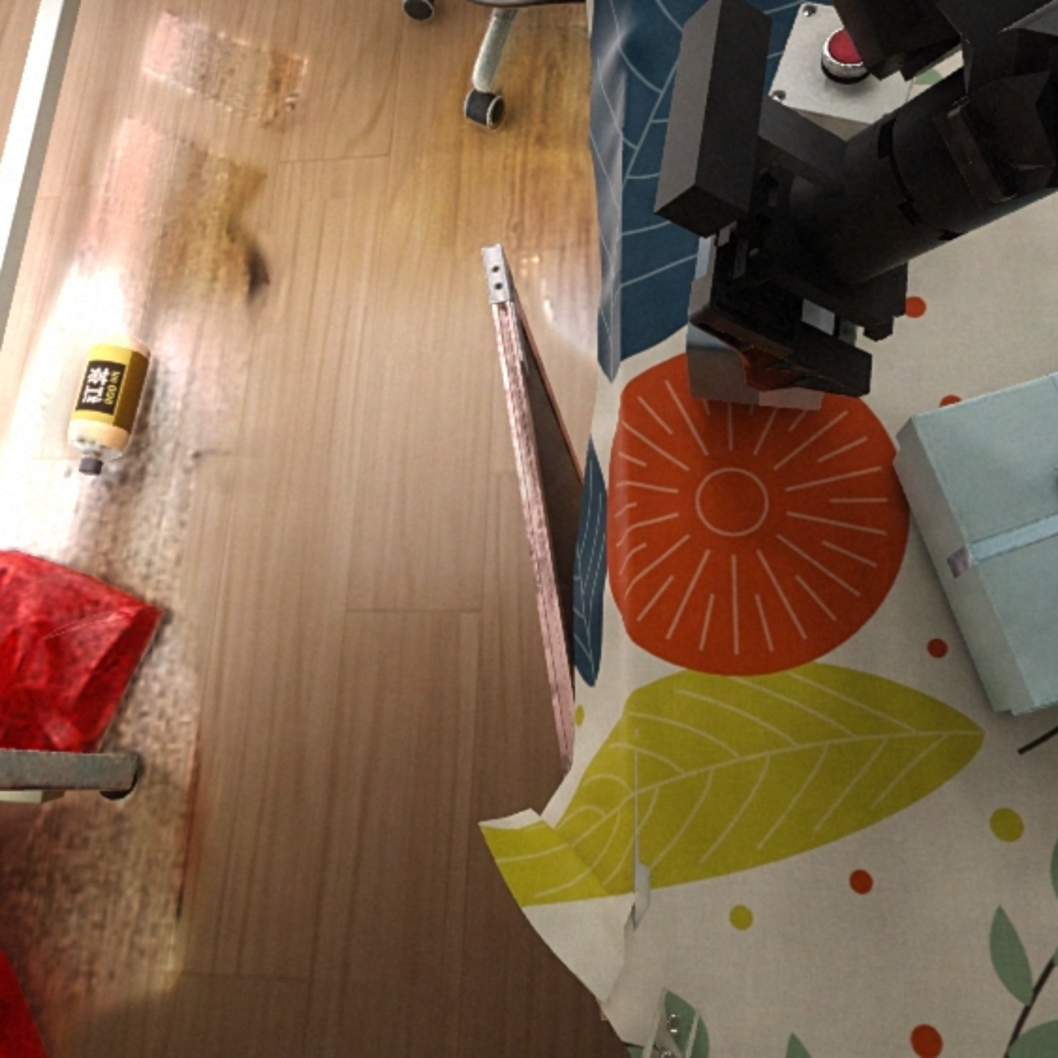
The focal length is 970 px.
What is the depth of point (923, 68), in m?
0.35
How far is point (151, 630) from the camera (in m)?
1.38
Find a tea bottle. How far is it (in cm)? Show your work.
Position in the image: (124, 363)
Edge pixels: (88, 475), (124, 334)
Span in the image = √((124 − 88)² + (475 − 334)²) = 146 px
Real span ≈ 21.7 cm
Distance = focal length × real span ÷ span in the image = 970 × 21.7 ÷ 146 = 144.2 cm
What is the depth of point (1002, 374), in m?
0.56
